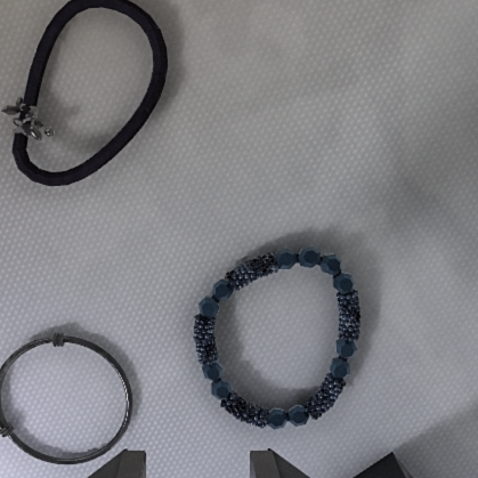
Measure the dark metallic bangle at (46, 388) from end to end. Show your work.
Actual size ≈ 5.1 cm
Endpoints: (5, 361), (120, 438)
Apparent size = √((120 − 5)² + (438 − 361)²) = 138 px
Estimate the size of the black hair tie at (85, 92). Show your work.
Actual size ≈ 6.5 cm
Endpoints: (37, 182), (135, 3)
Apparent size = √((135 − 37)² + (182 − 3)²) = 204 px
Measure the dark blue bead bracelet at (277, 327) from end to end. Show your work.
Actual size ≈ 6.4 cm
Endpoints: (262, 254), (299, 425)
Apparent size = √((299 − 262)² + (425 − 254)²) = 175 px
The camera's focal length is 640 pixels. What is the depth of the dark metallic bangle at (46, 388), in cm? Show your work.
Depth = focal length × actual size / apparent size = 640 × 5.1 / 138 = 23.7 cm
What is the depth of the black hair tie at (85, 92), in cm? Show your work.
Depth = focal length × actual size / apparent size = 640 × 6.5 / 204 = 20.4 cm
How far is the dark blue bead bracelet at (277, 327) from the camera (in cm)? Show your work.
Depth = focal length × actual size / apparent size = 640 × 6.4 / 175 = 23.4 cm
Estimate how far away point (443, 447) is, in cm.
23.9
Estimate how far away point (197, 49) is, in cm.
21.1
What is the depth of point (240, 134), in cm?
21.7
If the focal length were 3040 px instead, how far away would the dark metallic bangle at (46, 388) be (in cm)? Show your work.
Depth = focal length × actual size / apparent size = 3040 × 5.1 / 138 = 112.3 cm
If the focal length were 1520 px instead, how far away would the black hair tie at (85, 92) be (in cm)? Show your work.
Depth = focal length × actual size / apparent size = 1520 × 6.5 / 204 = 48.4 cm
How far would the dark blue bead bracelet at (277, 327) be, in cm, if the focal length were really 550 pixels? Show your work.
Depth = focal length × actual size / apparent size = 550 × 6.4 / 175 = 20.1 cm
